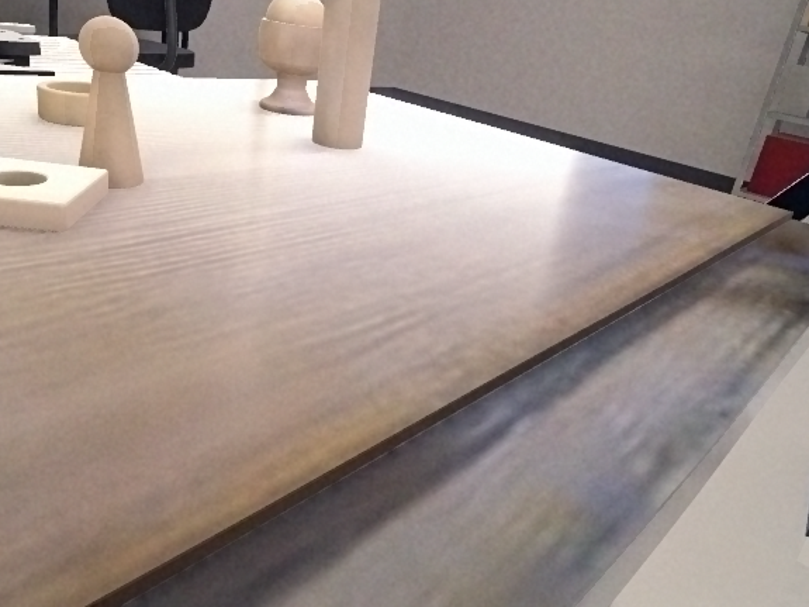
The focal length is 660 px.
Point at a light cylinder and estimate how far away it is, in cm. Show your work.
Position in the image: (339, 130)
Edge pixels: (319, 56), (372, 63)
Span in the image = √((372 - 319)² + (63 - 56)²) = 53 px
Physical span ≈ 2.8 cm
Distance = focal length × physical span / span in the image = 660 × 2.8 / 53 = 34.9 cm
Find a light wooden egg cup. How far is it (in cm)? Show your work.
Position in the image: (279, 49)
Edge pixels: (282, 113), (291, 24)
Span in the image = √((291 - 282)² + (113 - 24)²) = 89 px
Physical span ≈ 5.6 cm
Distance = focal length × physical span / span in the image = 660 × 5.6 / 89 = 41.5 cm
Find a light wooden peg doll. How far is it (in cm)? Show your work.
Position in the image: (109, 52)
Edge pixels: (106, 15), (111, 188)
Span in the image = √((111 - 106)² + (188 - 15)²) = 173 px
Physical span ≈ 6.1 cm
Distance = focal length × physical span / span in the image = 660 × 6.1 / 173 = 23.3 cm
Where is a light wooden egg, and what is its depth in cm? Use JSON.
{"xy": [306, 3], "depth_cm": 41.6}
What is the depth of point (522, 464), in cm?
13.7
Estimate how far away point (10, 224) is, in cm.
20.3
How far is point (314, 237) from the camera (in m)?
0.23
